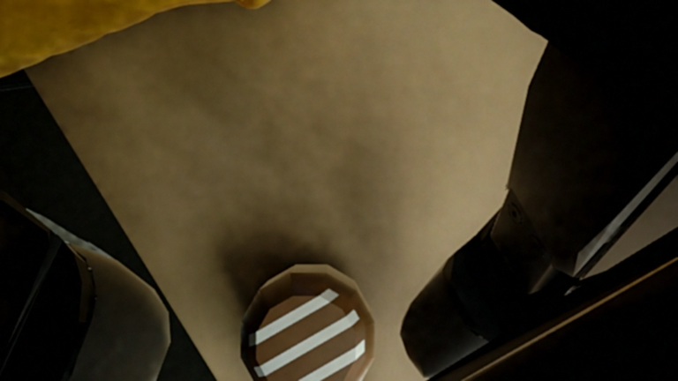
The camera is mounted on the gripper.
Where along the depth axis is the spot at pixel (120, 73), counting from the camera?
11.6 cm
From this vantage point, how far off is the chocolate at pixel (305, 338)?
9.1 cm
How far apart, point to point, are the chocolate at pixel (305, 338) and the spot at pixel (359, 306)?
1.2 cm
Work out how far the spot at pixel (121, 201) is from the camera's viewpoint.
11.4 cm
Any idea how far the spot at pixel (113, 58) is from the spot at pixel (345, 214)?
6.9 cm
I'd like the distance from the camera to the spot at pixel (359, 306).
9.4 cm
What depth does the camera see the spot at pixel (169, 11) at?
11.6 cm
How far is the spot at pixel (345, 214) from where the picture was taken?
11.4 cm
